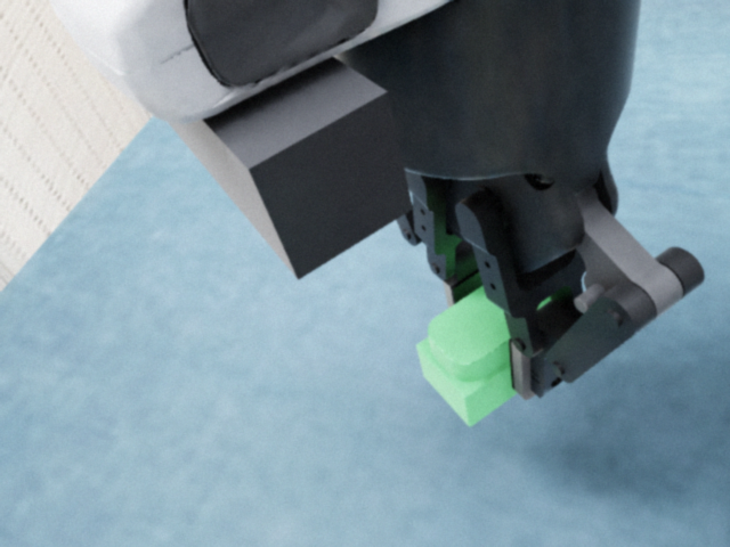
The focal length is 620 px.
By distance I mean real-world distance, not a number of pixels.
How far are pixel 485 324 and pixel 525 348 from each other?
0.090ft

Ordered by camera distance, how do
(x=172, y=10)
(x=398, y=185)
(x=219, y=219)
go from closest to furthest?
(x=172, y=10) → (x=398, y=185) → (x=219, y=219)

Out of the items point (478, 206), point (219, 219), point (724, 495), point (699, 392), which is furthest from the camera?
point (219, 219)

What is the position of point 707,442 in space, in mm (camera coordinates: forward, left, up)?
(300, -165, -82)

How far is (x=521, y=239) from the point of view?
0.575 ft

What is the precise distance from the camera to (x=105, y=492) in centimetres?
35.5

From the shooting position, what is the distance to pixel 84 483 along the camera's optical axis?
14.23 inches

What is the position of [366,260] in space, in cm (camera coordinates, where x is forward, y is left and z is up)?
(42.8, -0.1, 0.9)

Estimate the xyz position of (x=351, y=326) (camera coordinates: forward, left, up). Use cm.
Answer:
(39.4, 0.8, -3.4)

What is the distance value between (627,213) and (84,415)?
1.217 feet

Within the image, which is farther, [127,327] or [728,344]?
[127,327]

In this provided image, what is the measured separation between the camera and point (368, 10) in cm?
9.9

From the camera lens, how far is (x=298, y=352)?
0.390 meters

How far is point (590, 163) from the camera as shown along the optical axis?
151mm

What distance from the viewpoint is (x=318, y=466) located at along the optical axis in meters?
0.336

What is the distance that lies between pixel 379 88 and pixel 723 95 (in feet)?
1.500

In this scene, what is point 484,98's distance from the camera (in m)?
0.130

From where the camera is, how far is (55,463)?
14.77 inches

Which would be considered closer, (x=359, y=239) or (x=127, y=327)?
(x=359, y=239)

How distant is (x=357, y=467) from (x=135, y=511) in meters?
0.126

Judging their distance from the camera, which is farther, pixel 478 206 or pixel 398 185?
pixel 478 206

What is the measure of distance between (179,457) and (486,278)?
24.2cm

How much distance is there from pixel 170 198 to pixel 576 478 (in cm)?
38.3
